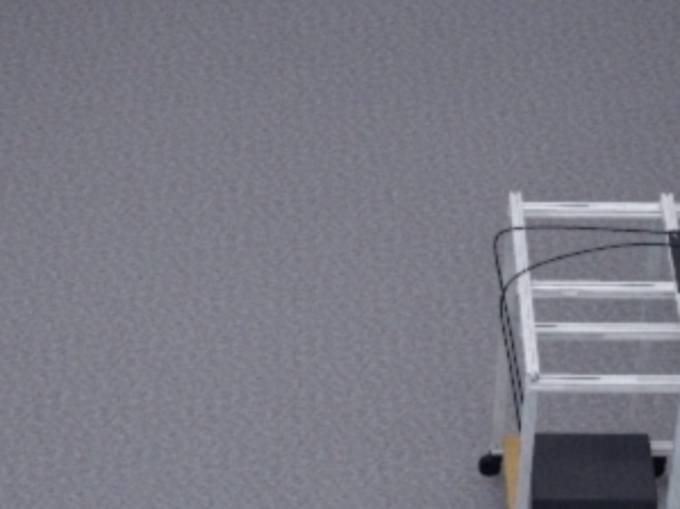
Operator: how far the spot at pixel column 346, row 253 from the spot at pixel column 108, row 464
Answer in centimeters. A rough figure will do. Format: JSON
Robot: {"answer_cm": 77}
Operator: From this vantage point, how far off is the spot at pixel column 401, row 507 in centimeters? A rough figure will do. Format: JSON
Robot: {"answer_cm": 481}
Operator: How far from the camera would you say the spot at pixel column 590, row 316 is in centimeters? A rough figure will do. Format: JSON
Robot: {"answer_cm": 524}
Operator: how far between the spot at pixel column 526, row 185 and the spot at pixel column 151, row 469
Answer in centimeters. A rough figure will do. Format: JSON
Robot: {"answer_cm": 114}
